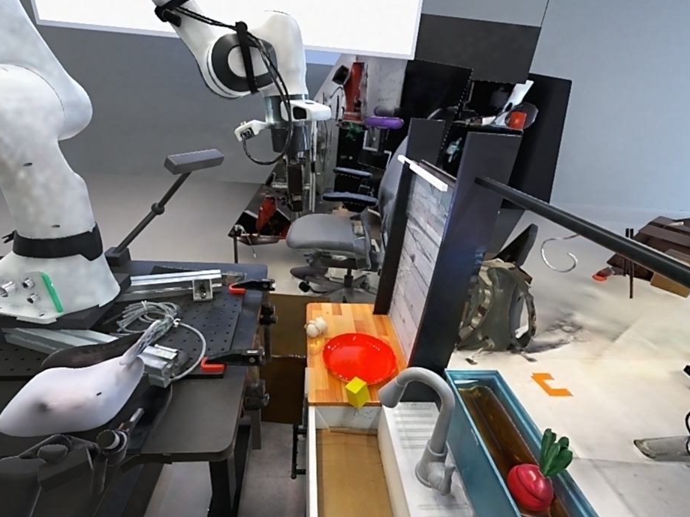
Relative to the camera, the red plate @ (375, 359) sits at a depth of 87.5 cm.
Seen from the camera, the spot at (536, 364) lies at a depth of 185.0 cm.
The toy radish @ (536, 485) is at a depth of 44.8 cm.
The distance between the lens and the grey tap @ (384, 395) is 58.5 cm.
The red plate @ (375, 359) and the spot at (536, 364) sit about 137.3 cm from each other.
Straight-line distance, the spot at (503, 488) to the grey tap @ (384, 395): 20.7 cm.
